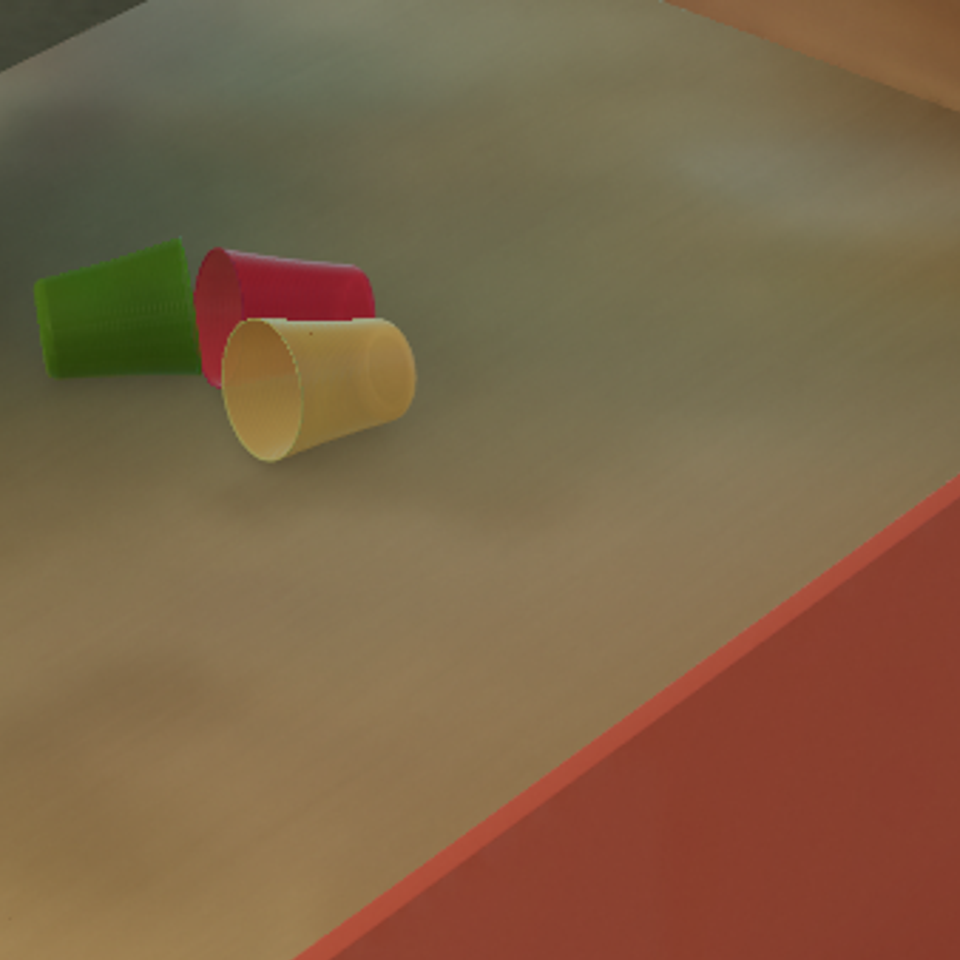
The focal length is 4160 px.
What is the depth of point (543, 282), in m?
2.300
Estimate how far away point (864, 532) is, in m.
2.096
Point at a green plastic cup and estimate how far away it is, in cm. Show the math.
Pixel: (120, 305)
Edge pixels: (39, 329), (192, 305)
Apparent span = √((192 - 39)² + (329 - 305)²) = 155 px
Actual span ≈ 8.1 cm
Depth = focal length · actual span / apparent span = 4160 · 8.1 / 155 = 217.4 cm
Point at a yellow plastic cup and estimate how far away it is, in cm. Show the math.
Pixel: (328, 362)
Edge pixels: (222, 390), (414, 390)
Apparent span = 414 - 222 = 192 px
Actual span ≈ 10.0 cm
Depth = focal length · actual span / apparent span = 4160 · 10.0 / 192 = 216.7 cm
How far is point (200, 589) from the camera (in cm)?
205.1
